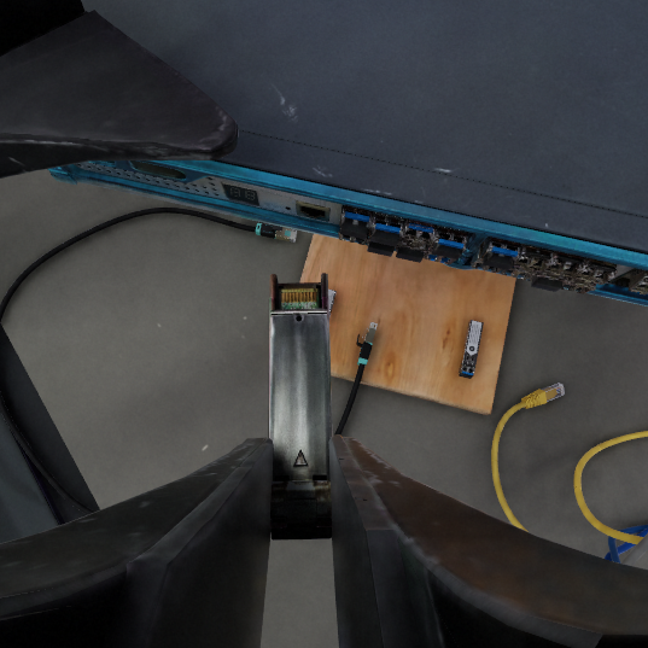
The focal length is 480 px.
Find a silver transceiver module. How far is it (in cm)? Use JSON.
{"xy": [293, 380], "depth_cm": 10.3}
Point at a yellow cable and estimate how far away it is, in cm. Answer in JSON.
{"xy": [636, 541], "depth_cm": 30.8}
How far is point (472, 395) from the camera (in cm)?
48.0
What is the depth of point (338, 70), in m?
0.211
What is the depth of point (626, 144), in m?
0.207
